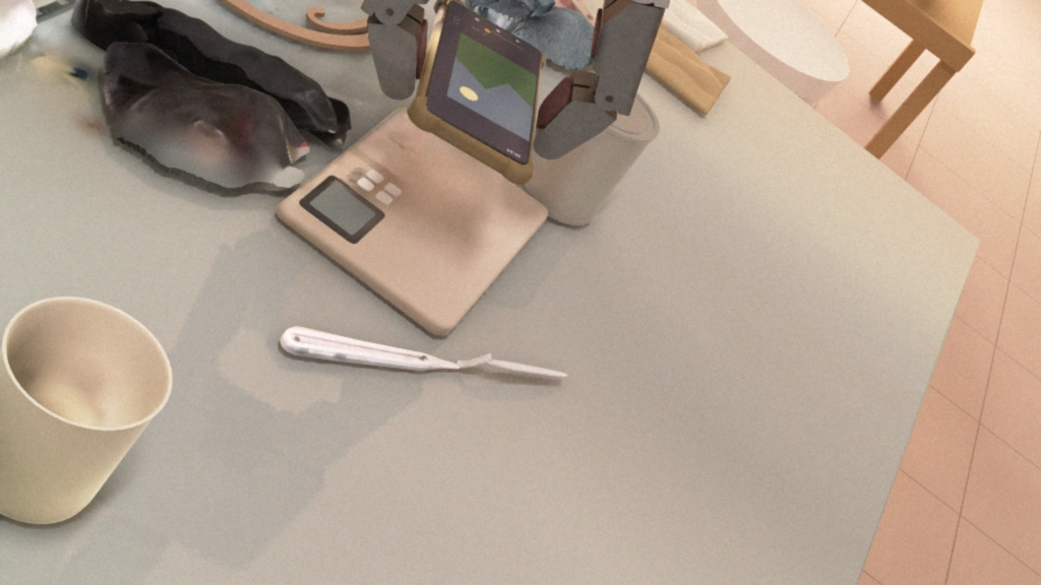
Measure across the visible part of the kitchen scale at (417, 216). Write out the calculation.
Real size ~ 12.4 cm
Edge pixels: (338, 156), (497, 277)
Apparent size = sqrt((497 - 338)**2 + (277 - 156)**2) = 200 px
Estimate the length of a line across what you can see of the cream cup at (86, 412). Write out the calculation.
Real size ~ 9.0 cm
Edge pixels: (86, 298), (86, 505)
Apparent size = 505 - 298 = 207 px
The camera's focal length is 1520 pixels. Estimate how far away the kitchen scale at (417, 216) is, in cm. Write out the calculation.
Distance from the camera = focal length * real size / apparent size = 1520 * 12.4 / 200 = 94.2 cm
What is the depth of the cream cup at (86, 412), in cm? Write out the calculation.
Distance from the camera = focal length * real size / apparent size = 1520 * 9.0 / 207 = 66.1 cm
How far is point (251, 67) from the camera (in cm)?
92.5
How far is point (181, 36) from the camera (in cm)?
90.9
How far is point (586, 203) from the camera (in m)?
1.029
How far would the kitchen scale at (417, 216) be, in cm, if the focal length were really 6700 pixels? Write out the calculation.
Distance from the camera = focal length * real size / apparent size = 6700 * 12.4 / 200 = 415.4 cm
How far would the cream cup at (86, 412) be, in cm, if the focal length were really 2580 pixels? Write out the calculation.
Distance from the camera = focal length * real size / apparent size = 2580 * 9.0 / 207 = 112.2 cm
